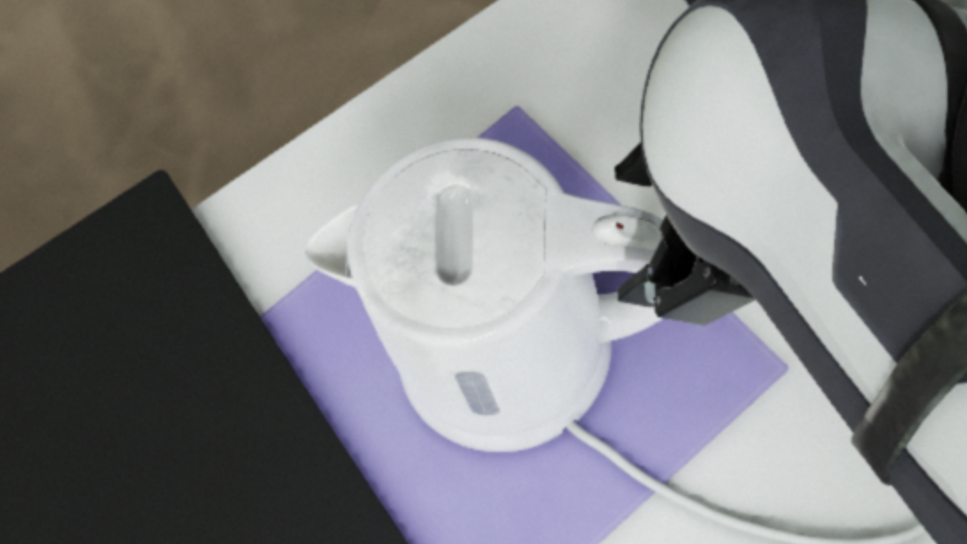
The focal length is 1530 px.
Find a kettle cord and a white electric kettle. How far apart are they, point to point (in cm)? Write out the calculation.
Kettle cord: pixel (778, 536), depth ≈ 90.0 cm
White electric kettle: pixel (521, 303), depth ≈ 79.7 cm
Difference across the image ≈ 20.4 cm
Depth difference = 90.0 − 79.7 = 10.3 cm
Distance = √(difference across the image² + depth difference²) = √(20.4² + 10.3²) = 22.9 cm
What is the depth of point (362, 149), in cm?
104.9
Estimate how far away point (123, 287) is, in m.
1.012
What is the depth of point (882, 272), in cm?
40.9
